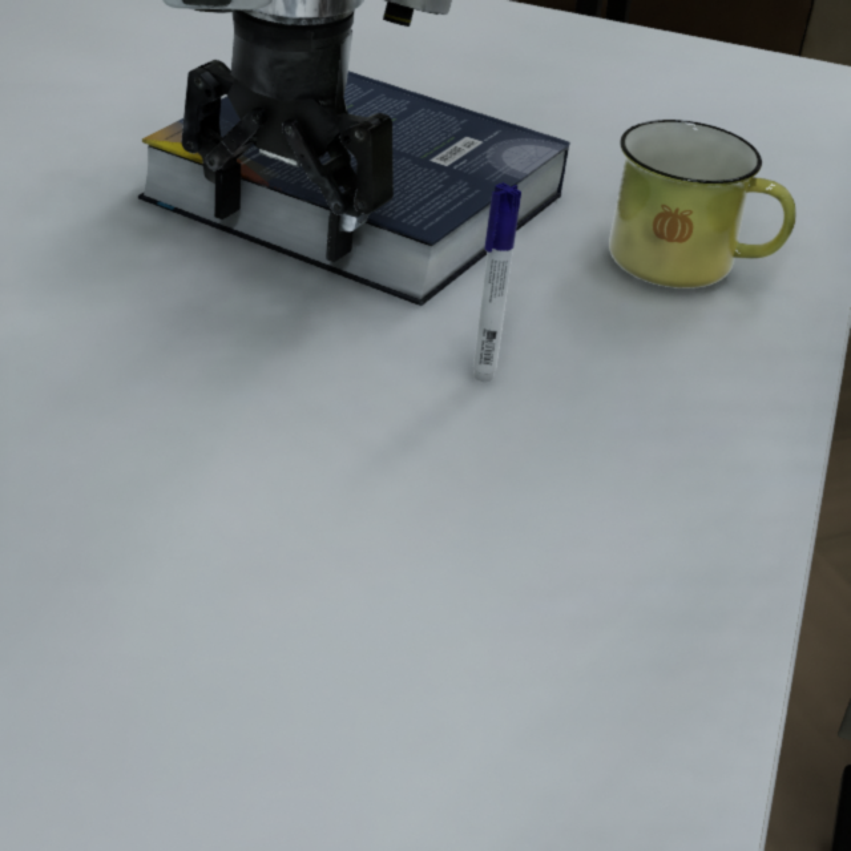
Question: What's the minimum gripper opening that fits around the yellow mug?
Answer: Roughly 4.8 inches.

